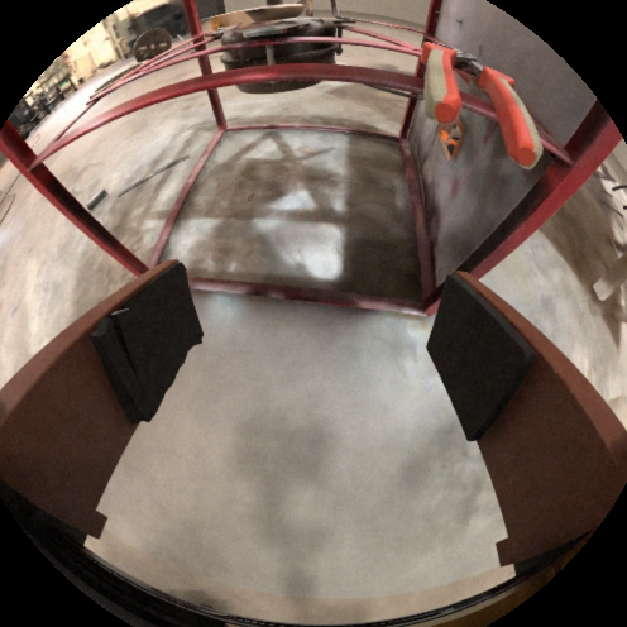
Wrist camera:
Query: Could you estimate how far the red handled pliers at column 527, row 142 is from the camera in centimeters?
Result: 5.5
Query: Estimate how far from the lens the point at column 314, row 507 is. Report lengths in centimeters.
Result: 33.2
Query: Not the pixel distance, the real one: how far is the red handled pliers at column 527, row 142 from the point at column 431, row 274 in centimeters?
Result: 40.7
